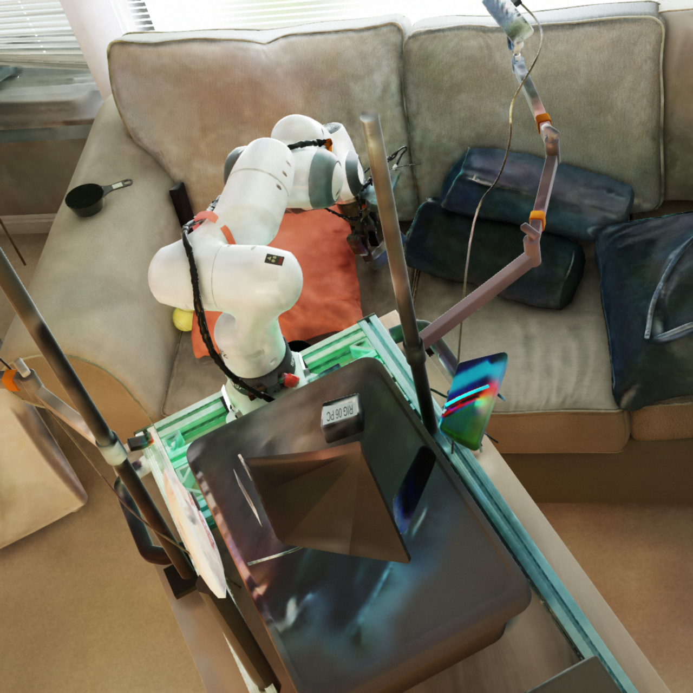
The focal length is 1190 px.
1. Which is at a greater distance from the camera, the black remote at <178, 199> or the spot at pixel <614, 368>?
The black remote at <178, 199>.
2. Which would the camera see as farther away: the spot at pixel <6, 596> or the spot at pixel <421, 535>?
The spot at pixel <6, 596>.
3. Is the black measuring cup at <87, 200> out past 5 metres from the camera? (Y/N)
N.
